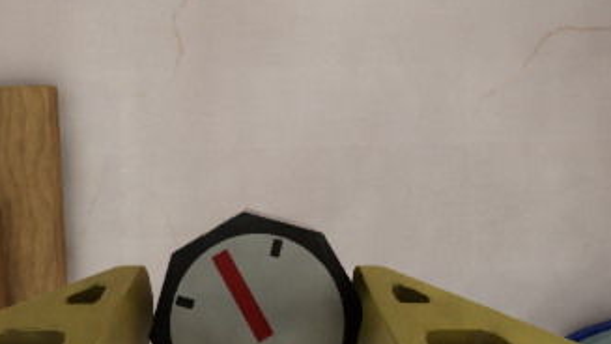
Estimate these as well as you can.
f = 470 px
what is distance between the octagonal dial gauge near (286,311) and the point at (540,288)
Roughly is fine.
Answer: 0.27 m
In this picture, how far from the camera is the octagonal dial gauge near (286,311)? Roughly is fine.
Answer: 0.08 m
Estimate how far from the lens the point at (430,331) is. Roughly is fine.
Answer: 0.07 m
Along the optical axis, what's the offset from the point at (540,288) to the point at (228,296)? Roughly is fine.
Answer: -0.22 m
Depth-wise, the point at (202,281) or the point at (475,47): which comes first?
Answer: the point at (202,281)
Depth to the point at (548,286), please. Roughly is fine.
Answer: 0.30 m
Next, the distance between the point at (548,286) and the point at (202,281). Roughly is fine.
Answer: 0.28 m
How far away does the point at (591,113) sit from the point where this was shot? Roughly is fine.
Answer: 0.30 m
